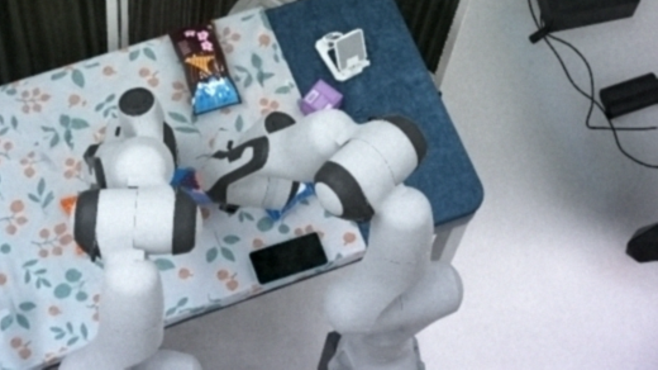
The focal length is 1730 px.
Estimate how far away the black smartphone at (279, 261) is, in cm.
355.4
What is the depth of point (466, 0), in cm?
408.7
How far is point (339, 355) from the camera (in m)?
3.373
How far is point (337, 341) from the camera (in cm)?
343.5
